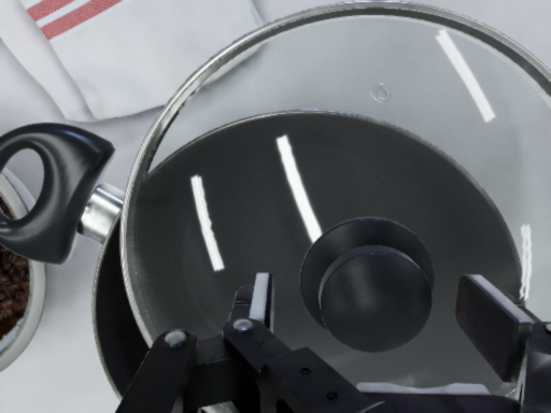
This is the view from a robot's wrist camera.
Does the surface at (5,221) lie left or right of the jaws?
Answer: left
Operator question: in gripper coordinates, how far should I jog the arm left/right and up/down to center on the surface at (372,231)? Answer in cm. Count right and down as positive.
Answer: (0.6, -2.1)
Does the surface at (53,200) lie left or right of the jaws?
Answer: left
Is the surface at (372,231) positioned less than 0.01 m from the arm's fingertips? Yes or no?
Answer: No.
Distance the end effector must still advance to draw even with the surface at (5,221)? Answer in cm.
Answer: 4.9
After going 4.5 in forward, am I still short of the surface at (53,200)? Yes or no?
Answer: No.
